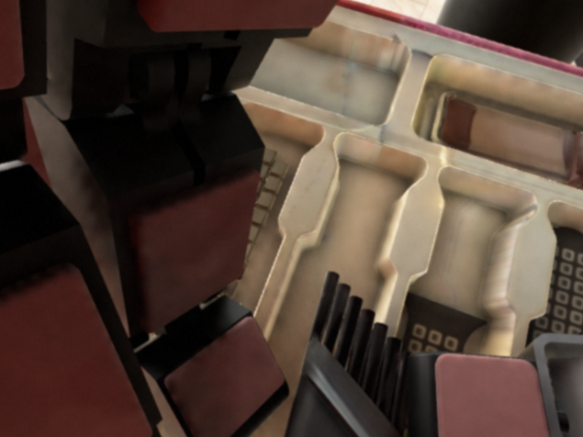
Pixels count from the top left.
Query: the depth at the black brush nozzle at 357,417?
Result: Roughly 3.2 in.
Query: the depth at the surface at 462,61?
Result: Roughly 6.2 in.
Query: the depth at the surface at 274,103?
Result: Roughly 6.0 in.
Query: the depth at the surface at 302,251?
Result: Roughly 5.9 in.
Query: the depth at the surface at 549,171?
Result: Roughly 6.0 in.
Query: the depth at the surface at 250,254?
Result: Roughly 5.8 in.
